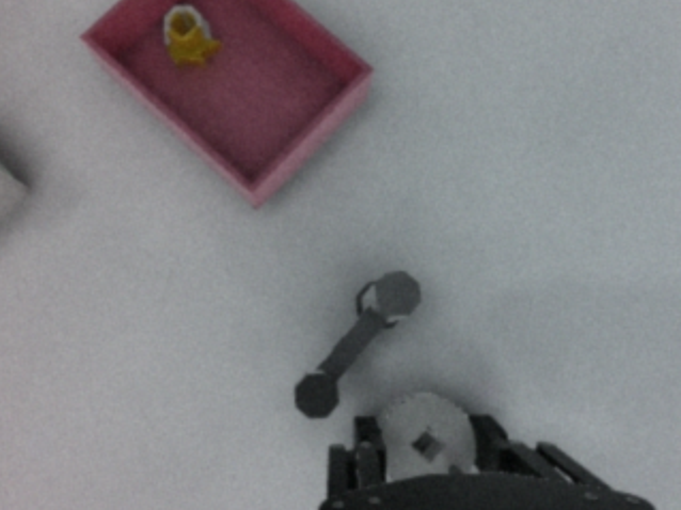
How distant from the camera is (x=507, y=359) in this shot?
214 millimetres

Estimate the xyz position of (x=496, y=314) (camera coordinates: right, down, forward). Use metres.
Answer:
(0.068, 0.027, 0.218)

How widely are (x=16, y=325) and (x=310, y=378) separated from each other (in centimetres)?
14.1

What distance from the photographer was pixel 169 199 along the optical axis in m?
0.217

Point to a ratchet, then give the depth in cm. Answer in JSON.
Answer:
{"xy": [195, 50], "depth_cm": 22.0}

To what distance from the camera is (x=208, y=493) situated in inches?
7.59

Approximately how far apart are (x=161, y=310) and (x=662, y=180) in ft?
0.771

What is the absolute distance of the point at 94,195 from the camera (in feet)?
0.704

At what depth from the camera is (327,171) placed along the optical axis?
22.5cm

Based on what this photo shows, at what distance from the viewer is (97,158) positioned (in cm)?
21.8

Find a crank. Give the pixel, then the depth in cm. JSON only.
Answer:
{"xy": [312, 402], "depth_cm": 15.0}

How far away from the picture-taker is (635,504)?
0.434 ft

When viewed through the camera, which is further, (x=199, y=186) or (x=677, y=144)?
(x=677, y=144)

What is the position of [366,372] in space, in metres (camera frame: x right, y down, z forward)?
(0.011, 0.051, 0.208)

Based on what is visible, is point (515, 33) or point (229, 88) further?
point (515, 33)

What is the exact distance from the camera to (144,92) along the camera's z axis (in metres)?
0.199

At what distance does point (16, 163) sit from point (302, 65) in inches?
5.45

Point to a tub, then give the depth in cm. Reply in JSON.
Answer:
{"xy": [229, 107], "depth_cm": 22.3}

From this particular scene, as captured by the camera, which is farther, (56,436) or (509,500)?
(56,436)

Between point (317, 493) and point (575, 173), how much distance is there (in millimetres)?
183
